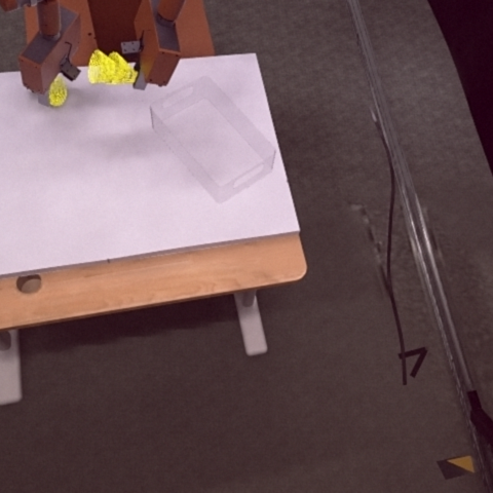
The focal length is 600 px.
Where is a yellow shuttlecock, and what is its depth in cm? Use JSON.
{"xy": [112, 66], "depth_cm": 117.8}
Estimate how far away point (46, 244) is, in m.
1.189
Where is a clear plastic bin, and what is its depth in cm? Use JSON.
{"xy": [195, 129], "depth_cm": 135.5}
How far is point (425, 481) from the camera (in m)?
1.689
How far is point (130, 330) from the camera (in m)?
1.761
